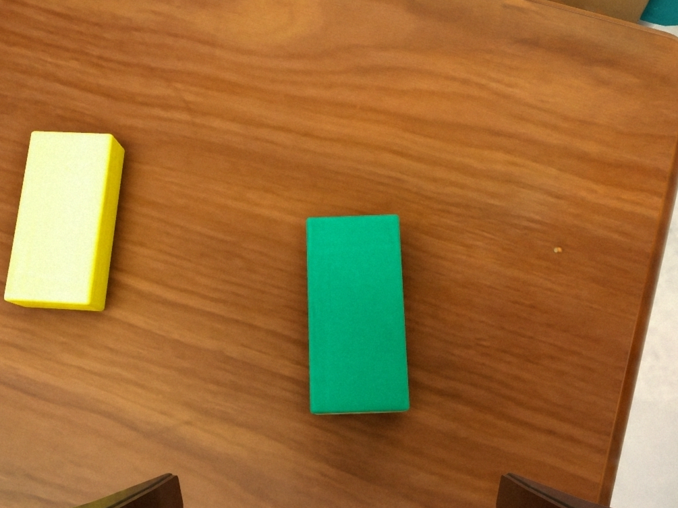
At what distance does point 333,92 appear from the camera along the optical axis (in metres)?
0.26

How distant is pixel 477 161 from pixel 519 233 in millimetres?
30

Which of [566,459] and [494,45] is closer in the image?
[566,459]

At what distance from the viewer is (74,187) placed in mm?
233

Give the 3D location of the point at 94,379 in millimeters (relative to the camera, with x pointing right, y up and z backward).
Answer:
(-83, -43, -234)

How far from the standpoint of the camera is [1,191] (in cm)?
25.0

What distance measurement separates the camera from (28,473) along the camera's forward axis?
227 mm

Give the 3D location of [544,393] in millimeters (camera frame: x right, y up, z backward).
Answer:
(68, -47, -230)

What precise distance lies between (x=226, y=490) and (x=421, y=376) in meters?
0.07

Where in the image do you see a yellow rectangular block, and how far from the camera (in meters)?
[57,214], 0.231 meters

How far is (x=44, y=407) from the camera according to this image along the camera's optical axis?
23.2cm

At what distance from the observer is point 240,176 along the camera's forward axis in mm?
250

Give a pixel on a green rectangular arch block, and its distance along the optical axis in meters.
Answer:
(347,352), 0.204 meters

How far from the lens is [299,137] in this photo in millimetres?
253

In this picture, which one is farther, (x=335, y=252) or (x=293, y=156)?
(x=293, y=156)

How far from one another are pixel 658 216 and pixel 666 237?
0.01m

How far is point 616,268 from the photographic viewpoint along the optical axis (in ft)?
0.79

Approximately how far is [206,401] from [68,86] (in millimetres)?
130
